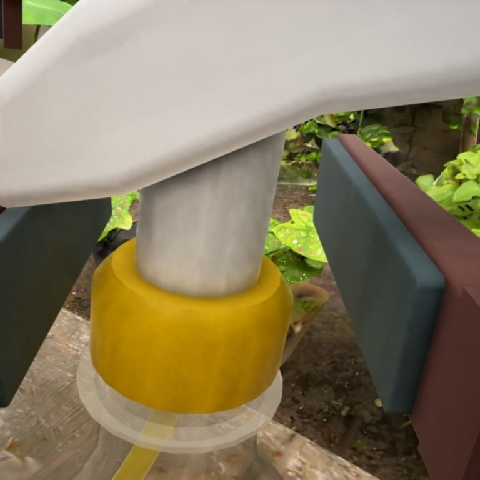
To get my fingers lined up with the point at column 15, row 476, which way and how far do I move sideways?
19.1 cm left.

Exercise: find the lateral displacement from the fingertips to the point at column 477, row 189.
24.1 cm right.

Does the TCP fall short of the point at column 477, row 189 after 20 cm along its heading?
Yes.

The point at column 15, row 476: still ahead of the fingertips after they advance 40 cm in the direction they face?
No.

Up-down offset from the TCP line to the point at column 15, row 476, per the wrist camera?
34.9 cm down.

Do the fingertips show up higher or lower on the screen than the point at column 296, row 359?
Higher.

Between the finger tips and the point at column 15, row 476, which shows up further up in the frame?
The finger tips.

